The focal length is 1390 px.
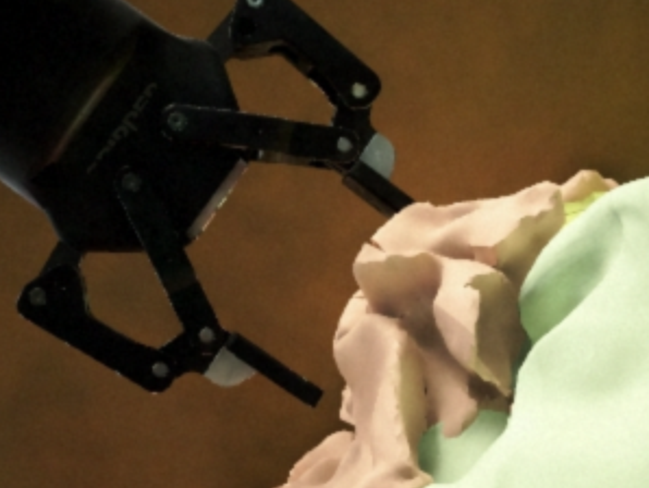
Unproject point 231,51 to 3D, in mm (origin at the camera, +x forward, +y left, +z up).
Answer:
(480, 32, 66)

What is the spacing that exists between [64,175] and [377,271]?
11.1 cm

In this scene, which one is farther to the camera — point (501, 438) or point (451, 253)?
point (451, 253)

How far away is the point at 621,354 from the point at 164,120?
0.571 ft

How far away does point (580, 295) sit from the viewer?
0.416 metres

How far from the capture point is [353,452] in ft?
1.502

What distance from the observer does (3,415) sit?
2.121 ft

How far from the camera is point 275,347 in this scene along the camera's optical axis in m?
0.626

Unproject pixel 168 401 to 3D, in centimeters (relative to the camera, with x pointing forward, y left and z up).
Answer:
(63.6, 7.2, -7.3)

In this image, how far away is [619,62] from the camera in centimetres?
58.8

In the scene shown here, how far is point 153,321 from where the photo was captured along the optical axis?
2.071 feet

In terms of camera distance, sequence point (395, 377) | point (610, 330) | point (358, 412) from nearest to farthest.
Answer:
point (610, 330) → point (395, 377) → point (358, 412)

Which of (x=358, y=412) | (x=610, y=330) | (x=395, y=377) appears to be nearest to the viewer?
(x=610, y=330)

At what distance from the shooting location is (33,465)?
0.649 m

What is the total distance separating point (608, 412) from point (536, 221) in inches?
3.78

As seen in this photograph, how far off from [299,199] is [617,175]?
0.137 meters

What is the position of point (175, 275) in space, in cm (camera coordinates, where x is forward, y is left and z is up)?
(46.1, 5.0, -1.0)

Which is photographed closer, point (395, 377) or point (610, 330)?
point (610, 330)

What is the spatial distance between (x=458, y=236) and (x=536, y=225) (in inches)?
1.00

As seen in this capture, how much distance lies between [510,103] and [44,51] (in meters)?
0.231

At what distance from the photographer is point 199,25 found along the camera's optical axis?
1.992ft

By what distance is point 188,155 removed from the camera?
469 mm
